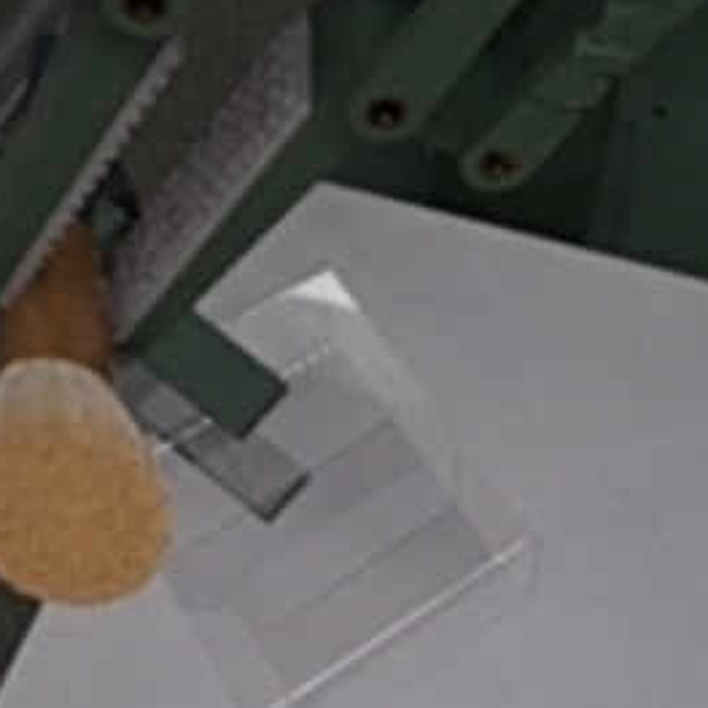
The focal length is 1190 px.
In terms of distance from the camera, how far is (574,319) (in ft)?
2.197

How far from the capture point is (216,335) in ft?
1.281

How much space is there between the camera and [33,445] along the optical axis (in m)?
0.171

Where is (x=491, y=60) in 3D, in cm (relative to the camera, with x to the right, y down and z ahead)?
(2.1, -4.5, 17.7)

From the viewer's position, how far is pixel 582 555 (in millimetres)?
600

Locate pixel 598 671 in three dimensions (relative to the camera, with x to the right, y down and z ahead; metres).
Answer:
(0.116, 0.148, 0.571)

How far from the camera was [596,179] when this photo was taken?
96.3cm

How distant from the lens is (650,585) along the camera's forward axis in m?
0.591

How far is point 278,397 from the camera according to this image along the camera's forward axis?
382 mm

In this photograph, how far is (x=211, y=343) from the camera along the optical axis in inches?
15.32

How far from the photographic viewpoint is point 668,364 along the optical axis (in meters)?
0.653

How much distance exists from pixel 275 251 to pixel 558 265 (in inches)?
6.52

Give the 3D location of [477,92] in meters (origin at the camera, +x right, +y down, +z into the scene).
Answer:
(0.018, -0.038, 0.170)
